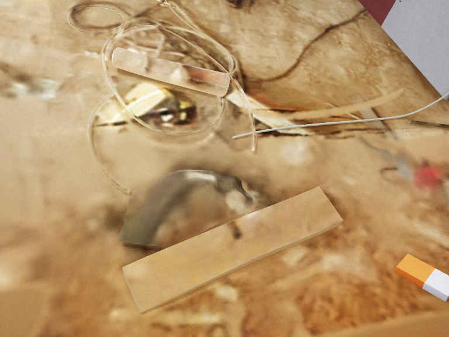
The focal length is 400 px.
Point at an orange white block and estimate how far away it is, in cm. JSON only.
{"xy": [422, 270], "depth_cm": 72.6}
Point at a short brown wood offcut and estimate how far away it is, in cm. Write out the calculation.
Position in the image: (208, 248)
Edges: (130, 290), (330, 202)
Size in pixels = sqrt((330 - 130)^2 + (290 - 202)^2) = 219 px
Real size: about 41.5 cm
Distance from the camera = focal length * real size / size in pixels = 400 * 41.5 / 219 = 75.8 cm
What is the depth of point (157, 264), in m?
0.69
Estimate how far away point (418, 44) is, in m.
1.03
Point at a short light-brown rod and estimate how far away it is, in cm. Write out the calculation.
Position in the image: (179, 73)
Edges: (111, 56), (229, 86)
Size in pixels = sqrt((229 - 111)^2 + (86 - 56)^2) = 122 px
Real size: about 27.2 cm
Distance from the camera = focal length * real size / size in pixels = 400 * 27.2 / 122 = 89.2 cm
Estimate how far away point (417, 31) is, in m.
1.02
